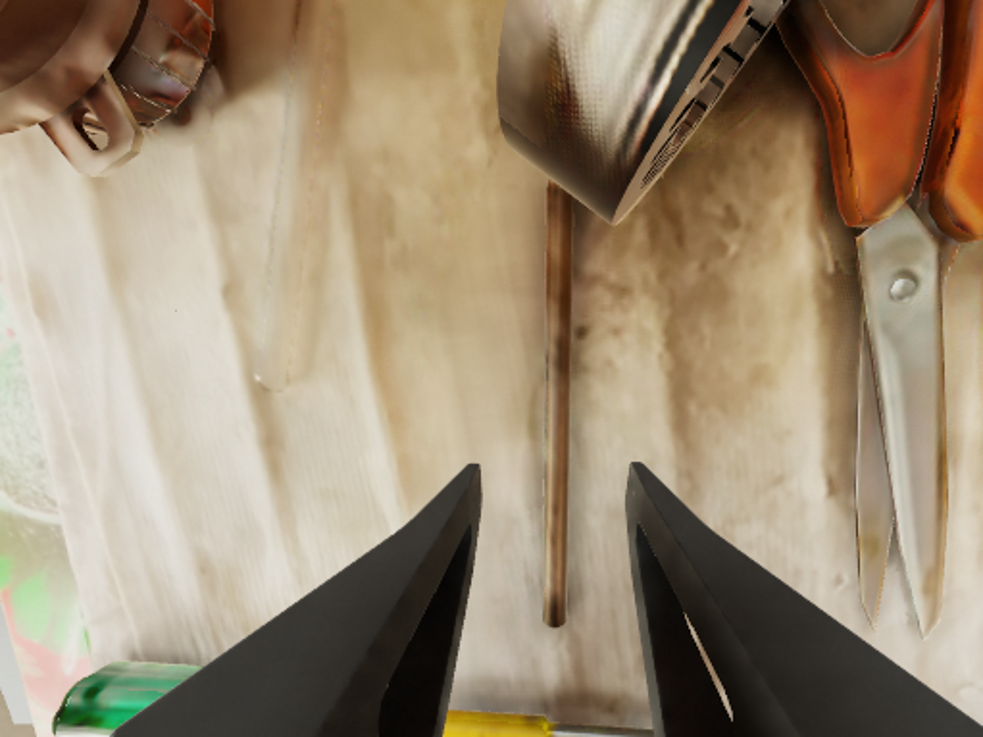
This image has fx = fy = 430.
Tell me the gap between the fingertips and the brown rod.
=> 7.1 cm
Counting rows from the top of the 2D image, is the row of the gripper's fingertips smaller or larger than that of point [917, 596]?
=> smaller
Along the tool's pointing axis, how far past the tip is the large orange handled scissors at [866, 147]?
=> 5.0 cm
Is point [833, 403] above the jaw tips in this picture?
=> yes
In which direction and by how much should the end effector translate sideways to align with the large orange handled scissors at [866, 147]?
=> 8.7 cm to the right
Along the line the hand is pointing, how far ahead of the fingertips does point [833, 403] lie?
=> 3.4 cm
